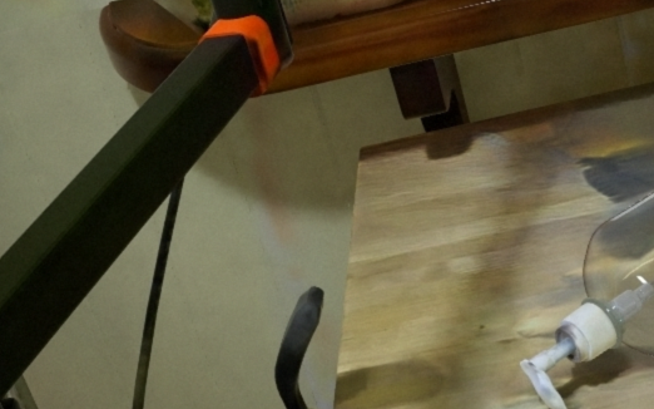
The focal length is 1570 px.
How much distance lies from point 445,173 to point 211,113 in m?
0.661

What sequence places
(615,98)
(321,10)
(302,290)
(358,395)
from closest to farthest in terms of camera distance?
(358,395)
(321,10)
(615,98)
(302,290)

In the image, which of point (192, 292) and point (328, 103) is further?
point (192, 292)

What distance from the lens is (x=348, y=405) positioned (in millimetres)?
1003

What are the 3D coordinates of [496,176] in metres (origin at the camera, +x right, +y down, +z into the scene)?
(0.131, -0.022, 1.208)

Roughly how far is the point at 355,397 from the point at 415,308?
98 mm

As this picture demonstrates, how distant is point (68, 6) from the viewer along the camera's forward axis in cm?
133.1

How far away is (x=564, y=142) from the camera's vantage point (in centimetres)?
122.5

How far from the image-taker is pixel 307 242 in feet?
4.695

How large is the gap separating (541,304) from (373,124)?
0.370 meters

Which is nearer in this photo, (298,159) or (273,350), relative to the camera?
(298,159)

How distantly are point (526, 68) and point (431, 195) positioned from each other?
0.186 metres

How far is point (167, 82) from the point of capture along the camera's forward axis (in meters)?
0.592

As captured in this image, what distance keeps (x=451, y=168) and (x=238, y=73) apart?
644mm

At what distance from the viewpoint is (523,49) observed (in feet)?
4.349

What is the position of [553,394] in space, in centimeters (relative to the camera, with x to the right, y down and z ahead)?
(13.0, 10.9, 90.0)

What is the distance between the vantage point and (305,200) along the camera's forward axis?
1409 mm

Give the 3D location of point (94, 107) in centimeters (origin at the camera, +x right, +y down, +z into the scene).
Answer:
(-20.2, -8.4, 137.6)

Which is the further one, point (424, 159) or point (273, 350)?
point (273, 350)

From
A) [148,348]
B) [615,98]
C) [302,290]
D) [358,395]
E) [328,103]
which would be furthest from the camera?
[302,290]

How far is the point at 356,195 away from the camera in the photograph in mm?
1247

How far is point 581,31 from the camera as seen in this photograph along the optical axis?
4.313 feet

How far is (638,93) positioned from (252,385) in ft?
1.599
